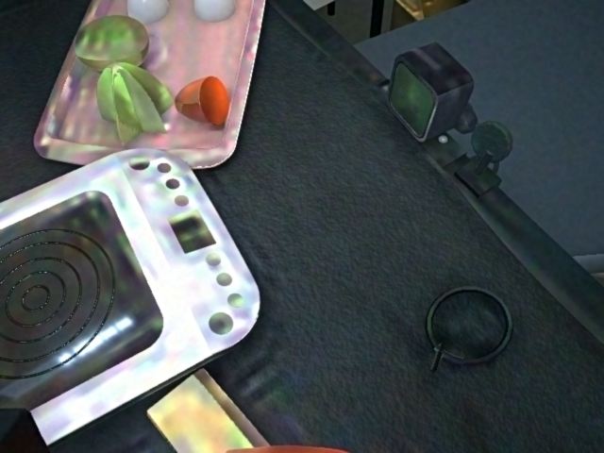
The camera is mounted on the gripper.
Report the point-to-point distance between the dark ring at <494, 297> and the point at <158, 230>. In metres, please.

0.206

Please estimate how far the point at <243, 261> lies from the point at <161, 226>. In metres, please.

0.054

what depth is the dark ring at <494, 297> at
In metres, please.

0.307

Find the real distance, not the image one, between the point at <156, 376> and the point at <157, 231>. In metres, please.

0.086

How far into the scene is the point at <161, 226>, counting from the camera (metres)?

0.309

Which has the larger distance to the camera, the point at <158, 230> or the point at <156, 376>?

point at <158, 230>

Need the closer of the point at <157, 231> and the point at <119, 407> to the camera.

point at <119, 407>

